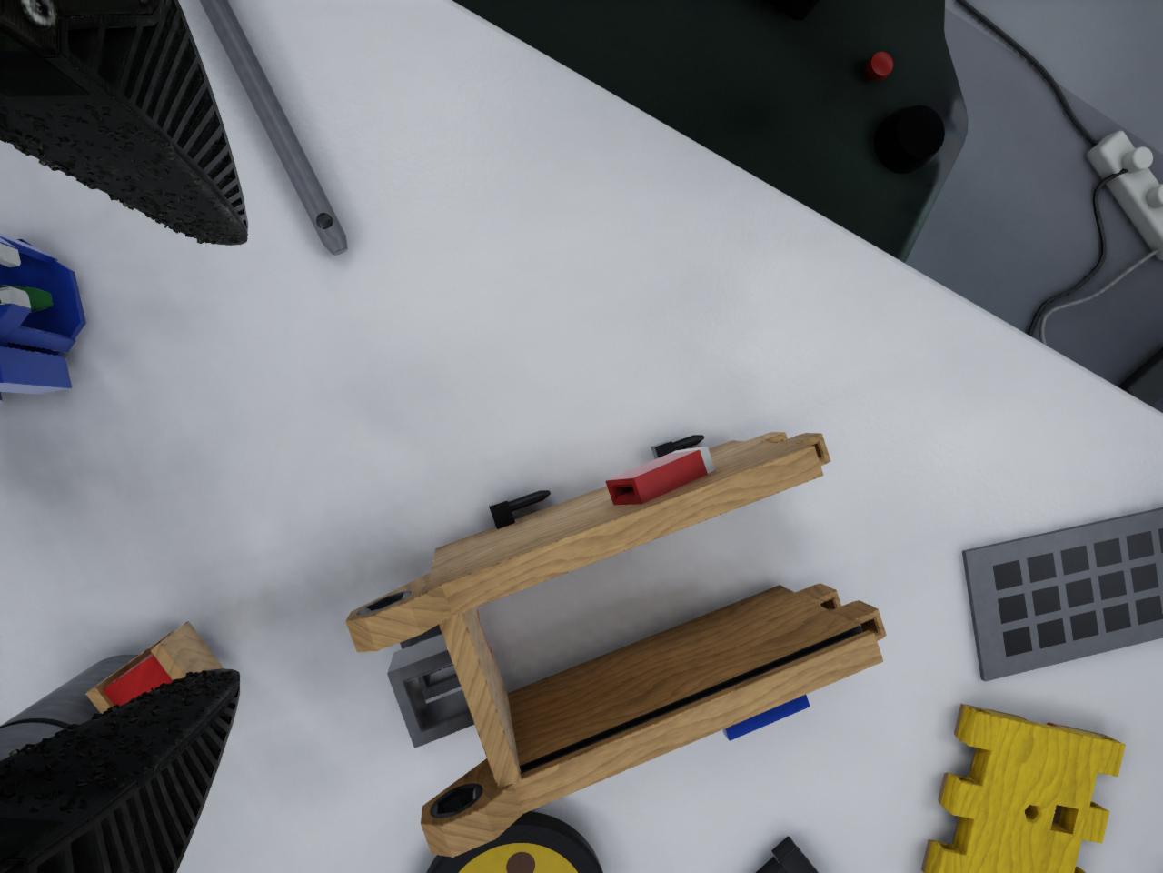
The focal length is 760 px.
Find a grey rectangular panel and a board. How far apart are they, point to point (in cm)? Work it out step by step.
Grey rectangular panel: at (1087, 596), depth ≈ 36.5 cm
Board: at (1038, 757), depth ≈ 35.2 cm
Offset across the image ≈ 7.8 cm
Depth offset = 36.5 - 35.2 = 1.3 cm
Total distance = √(offset across the image² + depth offset²) = √(7.8² + 1.3²) = 7.9 cm
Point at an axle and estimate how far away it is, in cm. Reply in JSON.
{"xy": [234, 36], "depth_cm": 29.2}
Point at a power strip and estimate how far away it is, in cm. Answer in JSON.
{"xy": [1133, 164], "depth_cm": 118.3}
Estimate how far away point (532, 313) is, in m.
0.33
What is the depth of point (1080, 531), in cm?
36.4
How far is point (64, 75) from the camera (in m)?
0.11
